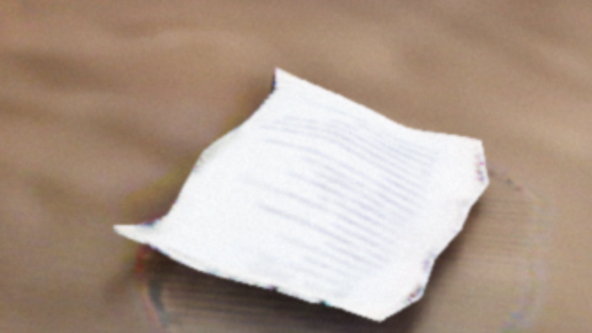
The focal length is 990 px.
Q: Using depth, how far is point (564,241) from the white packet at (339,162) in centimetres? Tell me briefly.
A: A string stretched from point (564,241) to the white packet at (339,162) would measure 3.8 cm.
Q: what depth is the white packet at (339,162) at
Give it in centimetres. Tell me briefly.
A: The distance between the lens and the white packet at (339,162) is 16.1 cm.
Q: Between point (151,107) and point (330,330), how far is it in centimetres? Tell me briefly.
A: In the real scene, point (330,330) and point (151,107) are separated by 5.7 cm, point to point.
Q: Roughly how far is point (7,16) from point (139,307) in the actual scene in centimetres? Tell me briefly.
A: The segment joining point (7,16) and point (139,307) has a length of 7.8 cm.
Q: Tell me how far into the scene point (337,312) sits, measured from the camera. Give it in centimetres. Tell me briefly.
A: From the lens, point (337,312) is about 14.8 cm away.
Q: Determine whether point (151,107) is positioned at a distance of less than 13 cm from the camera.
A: No
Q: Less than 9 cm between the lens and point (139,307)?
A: No
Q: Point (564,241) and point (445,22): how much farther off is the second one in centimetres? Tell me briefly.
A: Point (445,22) is more remote from the camera than point (564,241) by 3.9 cm.
